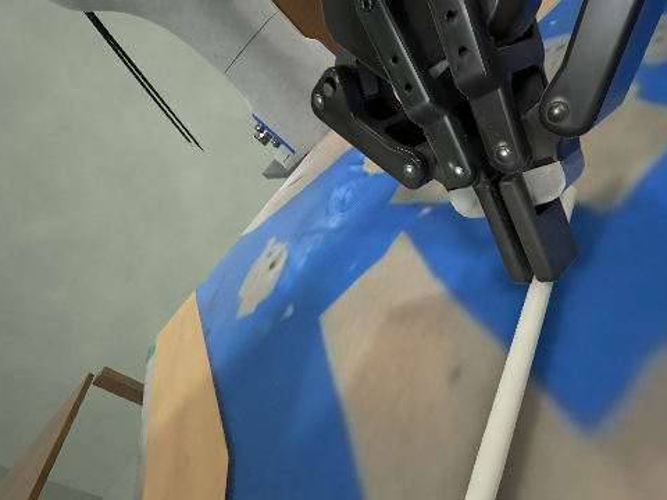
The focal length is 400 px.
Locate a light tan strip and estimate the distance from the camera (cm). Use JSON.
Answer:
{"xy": [181, 415], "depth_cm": 29.7}

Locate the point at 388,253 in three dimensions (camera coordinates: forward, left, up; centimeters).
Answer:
(23.0, -3.2, -0.2)

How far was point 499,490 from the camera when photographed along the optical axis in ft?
0.348

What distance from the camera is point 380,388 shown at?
0.166m

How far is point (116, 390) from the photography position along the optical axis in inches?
59.54

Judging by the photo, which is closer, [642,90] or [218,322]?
[642,90]

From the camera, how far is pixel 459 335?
15.2 centimetres

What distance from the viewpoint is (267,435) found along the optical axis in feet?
0.675

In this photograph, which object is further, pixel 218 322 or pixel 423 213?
pixel 218 322

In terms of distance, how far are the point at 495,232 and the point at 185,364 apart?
315mm

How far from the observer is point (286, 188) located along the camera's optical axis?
0.516m

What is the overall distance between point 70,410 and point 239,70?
1.258m

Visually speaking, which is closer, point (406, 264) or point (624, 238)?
point (624, 238)

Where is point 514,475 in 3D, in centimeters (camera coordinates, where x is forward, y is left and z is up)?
(10.6, -5.0, -6.2)

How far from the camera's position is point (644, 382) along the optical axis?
0.313 ft

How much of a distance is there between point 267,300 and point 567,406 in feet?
0.802

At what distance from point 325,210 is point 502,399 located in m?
0.262

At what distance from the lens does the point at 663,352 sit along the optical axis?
0.315 feet
